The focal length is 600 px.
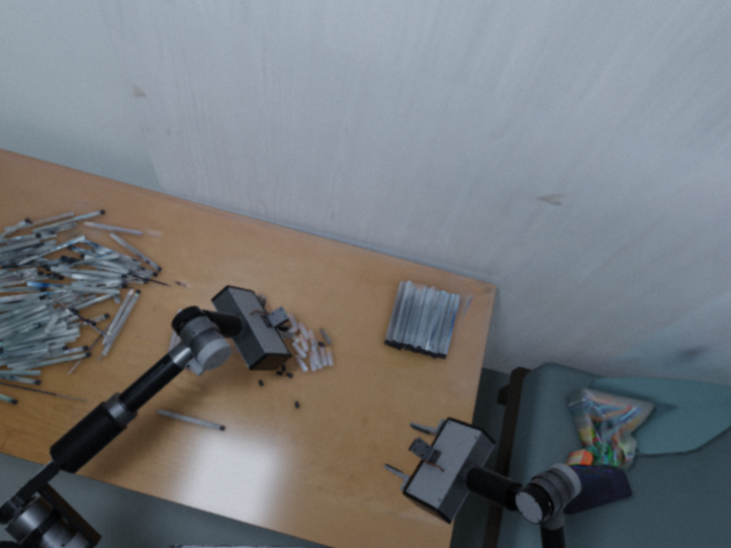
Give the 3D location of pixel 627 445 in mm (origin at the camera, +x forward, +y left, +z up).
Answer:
(1456, -627, -410)

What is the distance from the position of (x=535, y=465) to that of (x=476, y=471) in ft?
2.267

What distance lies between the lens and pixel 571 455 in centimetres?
155.1

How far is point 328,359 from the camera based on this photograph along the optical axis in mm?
1232

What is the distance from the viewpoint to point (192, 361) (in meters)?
0.894

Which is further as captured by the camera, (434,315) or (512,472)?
(512,472)

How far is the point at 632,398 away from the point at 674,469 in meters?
0.257

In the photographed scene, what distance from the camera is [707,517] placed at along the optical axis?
1.557m

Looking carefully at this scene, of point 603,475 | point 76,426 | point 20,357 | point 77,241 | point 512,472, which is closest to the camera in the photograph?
point 76,426

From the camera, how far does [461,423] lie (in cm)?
103.0

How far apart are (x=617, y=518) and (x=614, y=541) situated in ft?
0.183

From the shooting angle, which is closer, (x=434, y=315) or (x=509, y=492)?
(x=509, y=492)

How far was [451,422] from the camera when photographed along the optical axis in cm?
104.6

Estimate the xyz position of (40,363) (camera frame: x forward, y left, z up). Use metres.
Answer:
(1.154, 0.625, -0.172)

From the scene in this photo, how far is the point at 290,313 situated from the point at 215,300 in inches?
8.50

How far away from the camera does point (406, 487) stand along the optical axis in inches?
39.65

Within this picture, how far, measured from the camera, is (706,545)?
1.532m
